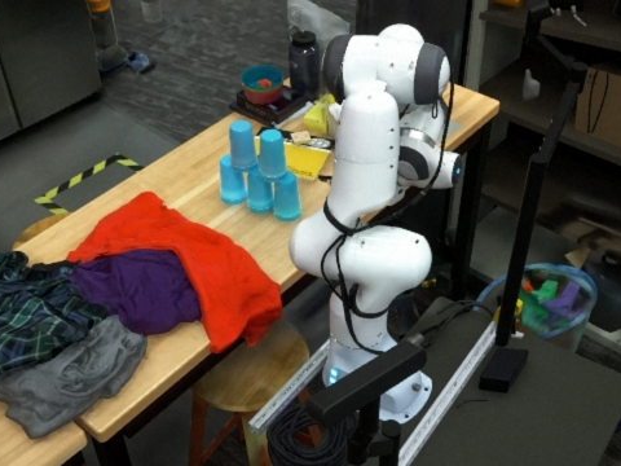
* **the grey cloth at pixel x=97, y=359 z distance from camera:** 1.67 meters.
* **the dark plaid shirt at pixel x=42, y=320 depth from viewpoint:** 1.67 meters.
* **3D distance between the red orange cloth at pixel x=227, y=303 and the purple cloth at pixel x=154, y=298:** 0.16 meters.
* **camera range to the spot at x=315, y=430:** 2.45 meters.
